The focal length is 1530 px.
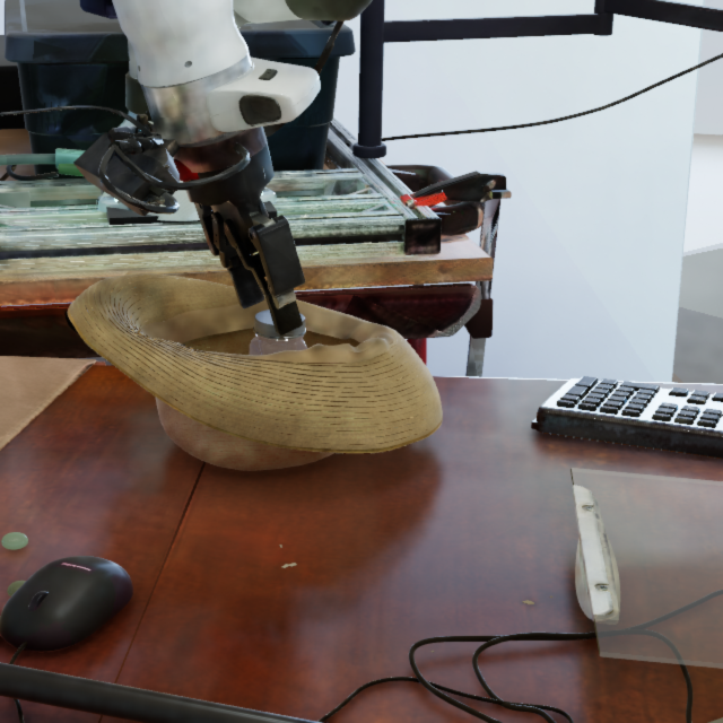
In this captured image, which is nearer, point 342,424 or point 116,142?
point 116,142

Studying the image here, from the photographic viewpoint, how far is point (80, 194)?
171.7cm

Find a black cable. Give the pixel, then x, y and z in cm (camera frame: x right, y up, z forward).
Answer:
[516, 636], at (10.0, -17.6, 98.0)

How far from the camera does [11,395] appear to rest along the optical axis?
1395 millimetres

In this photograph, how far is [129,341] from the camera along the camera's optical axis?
3.852 ft

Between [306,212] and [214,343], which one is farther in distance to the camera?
[306,212]

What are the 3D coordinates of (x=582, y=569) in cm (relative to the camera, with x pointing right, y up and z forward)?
(14.9, -14.1, 103.0)

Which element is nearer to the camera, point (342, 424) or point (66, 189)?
point (342, 424)

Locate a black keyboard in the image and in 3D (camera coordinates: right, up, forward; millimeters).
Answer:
(689, 428), at (275, -56, 1282)

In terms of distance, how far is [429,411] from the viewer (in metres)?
1.242

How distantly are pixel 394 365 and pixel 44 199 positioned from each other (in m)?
0.639

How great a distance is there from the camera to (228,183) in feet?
3.876

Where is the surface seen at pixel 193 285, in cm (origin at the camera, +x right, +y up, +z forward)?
(-14.9, 6.8, 136.0)

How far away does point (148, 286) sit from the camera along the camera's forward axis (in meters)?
1.320

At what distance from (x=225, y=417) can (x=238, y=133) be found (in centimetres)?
21.7

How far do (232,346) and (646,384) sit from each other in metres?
0.382

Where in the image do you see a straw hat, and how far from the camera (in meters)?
(373,364), 1.220 meters

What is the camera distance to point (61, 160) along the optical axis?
1.642 m

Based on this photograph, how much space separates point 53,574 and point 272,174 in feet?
1.242

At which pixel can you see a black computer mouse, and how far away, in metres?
(85,590), 0.989 metres

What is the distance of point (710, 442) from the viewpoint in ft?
4.176
